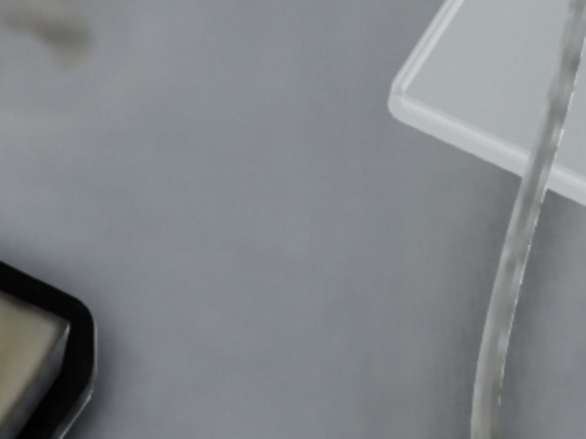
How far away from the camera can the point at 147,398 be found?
0.369 m

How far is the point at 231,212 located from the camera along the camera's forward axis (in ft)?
1.273

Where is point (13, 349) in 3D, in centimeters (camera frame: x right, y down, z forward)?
(-3.3, 1.5, 35.3)

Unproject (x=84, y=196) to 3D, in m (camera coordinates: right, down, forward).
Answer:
(-0.027, -0.003, 0.387)

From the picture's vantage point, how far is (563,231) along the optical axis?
0.393 meters

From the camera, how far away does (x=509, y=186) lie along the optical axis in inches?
15.60

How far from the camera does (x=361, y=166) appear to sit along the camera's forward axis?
39.5 centimetres

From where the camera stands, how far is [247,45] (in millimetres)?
405

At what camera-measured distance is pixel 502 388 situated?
377 mm

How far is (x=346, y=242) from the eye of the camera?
38.7cm

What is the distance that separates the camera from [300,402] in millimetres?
372
